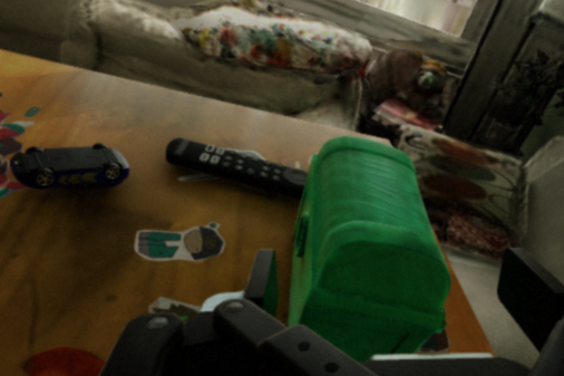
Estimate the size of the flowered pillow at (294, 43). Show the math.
True size ≈ 65.7 cm
Opposite edges: (166, 17), (368, 58)
Apparent size = √((368 - 166)² + (58 - 17)²) = 206 px
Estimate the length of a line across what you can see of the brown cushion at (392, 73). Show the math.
True size ≈ 13.8 cm
Opposite edges: (381, 57), (400, 85)
Apparent size = √((400 - 381)² + (85 - 57)²) = 34 px
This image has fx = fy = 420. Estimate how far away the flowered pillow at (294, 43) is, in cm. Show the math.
Distance = focal length × true size / apparent size = 420 × 65.7 / 206 = 134.0 cm
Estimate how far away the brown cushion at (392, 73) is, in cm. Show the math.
Distance = focal length × true size / apparent size = 420 × 13.8 / 34 = 170.5 cm
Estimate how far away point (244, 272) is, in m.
0.300
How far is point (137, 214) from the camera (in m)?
0.309
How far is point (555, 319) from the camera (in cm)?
12.5
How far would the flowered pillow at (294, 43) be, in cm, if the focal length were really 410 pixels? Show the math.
Distance = focal length × true size / apparent size = 410 × 65.7 / 206 = 130.8 cm
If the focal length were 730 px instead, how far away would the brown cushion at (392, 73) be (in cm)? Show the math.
Distance = focal length × true size / apparent size = 730 × 13.8 / 34 = 296.3 cm
